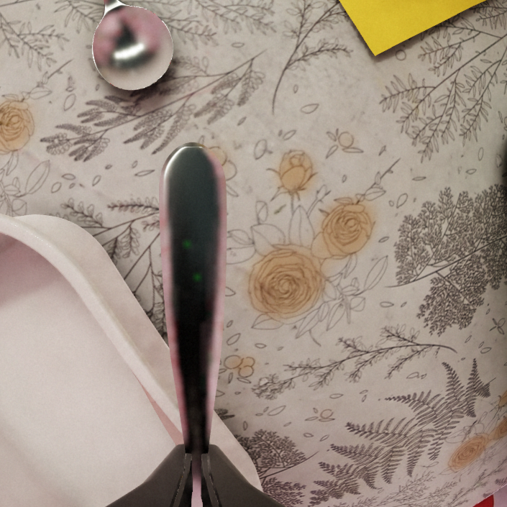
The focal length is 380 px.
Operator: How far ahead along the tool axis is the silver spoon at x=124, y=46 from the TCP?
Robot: 7.8 cm
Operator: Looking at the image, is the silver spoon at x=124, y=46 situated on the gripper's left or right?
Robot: Left
